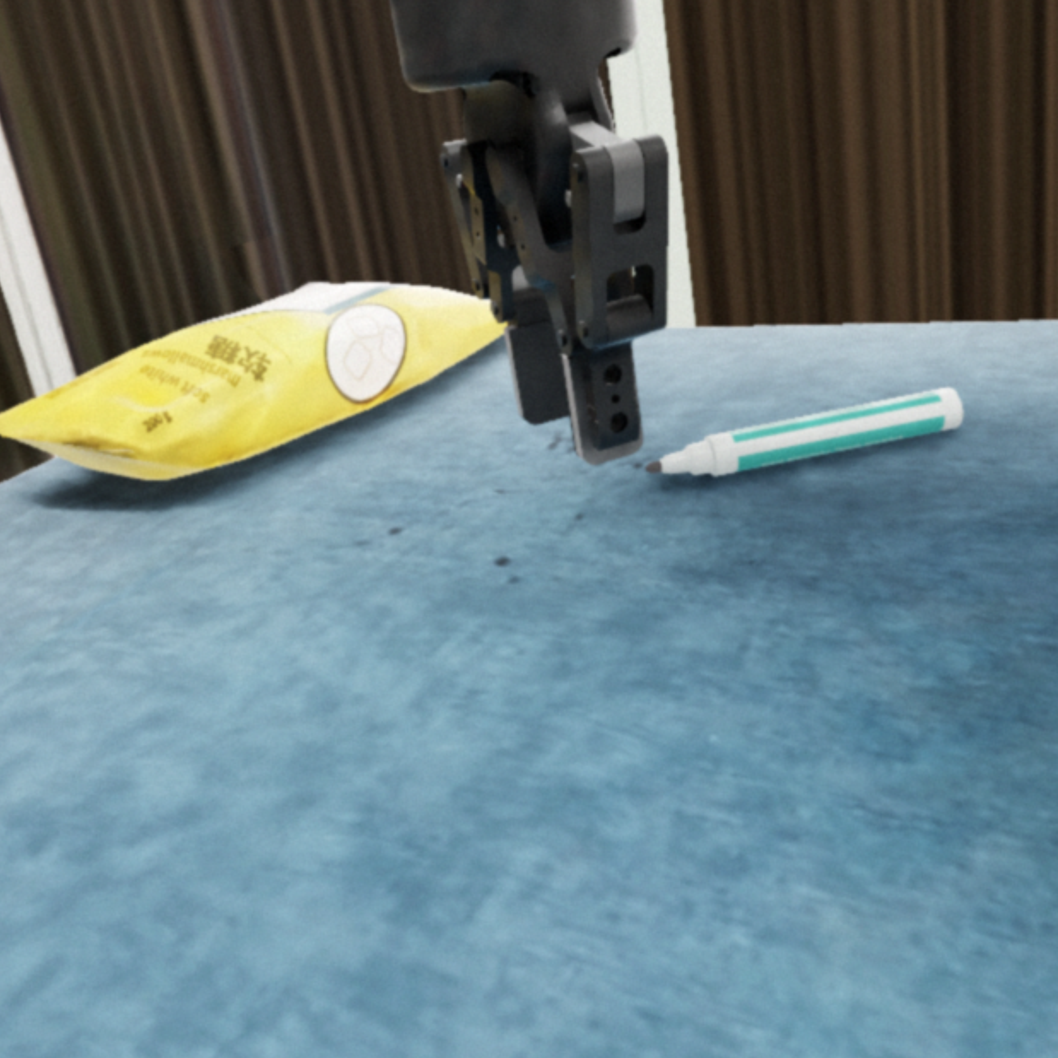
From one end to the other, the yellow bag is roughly 25.6 cm.
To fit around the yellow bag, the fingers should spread 7.3 cm.
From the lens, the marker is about 44.9 cm away.
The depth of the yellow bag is 50.8 cm.
